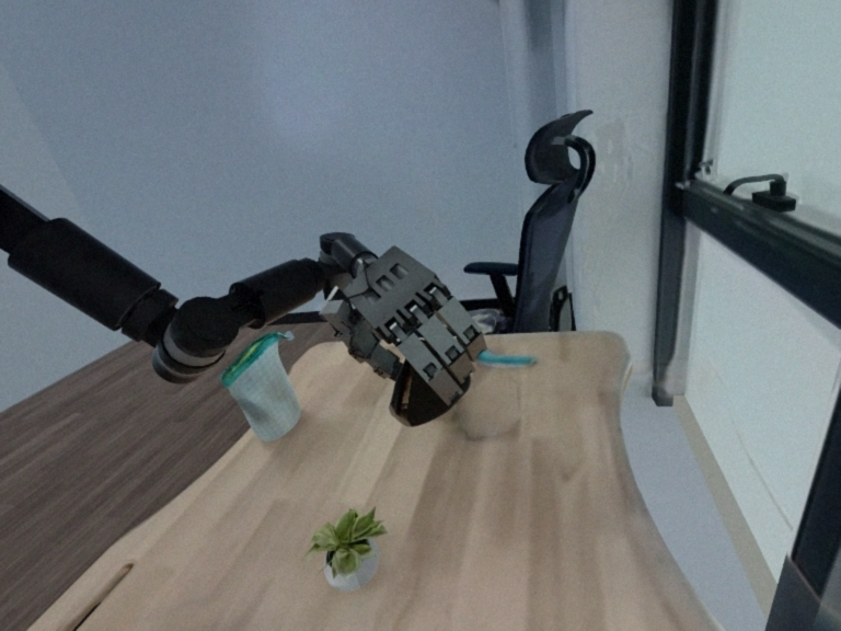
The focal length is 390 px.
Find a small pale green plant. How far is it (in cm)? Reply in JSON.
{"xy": [349, 537], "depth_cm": 46.0}
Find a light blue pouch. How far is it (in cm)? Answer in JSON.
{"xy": [267, 383], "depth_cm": 73.5}
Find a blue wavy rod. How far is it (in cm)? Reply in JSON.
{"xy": [506, 360], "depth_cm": 84.2}
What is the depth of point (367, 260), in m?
0.57
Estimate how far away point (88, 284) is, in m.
0.46
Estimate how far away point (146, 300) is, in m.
0.49
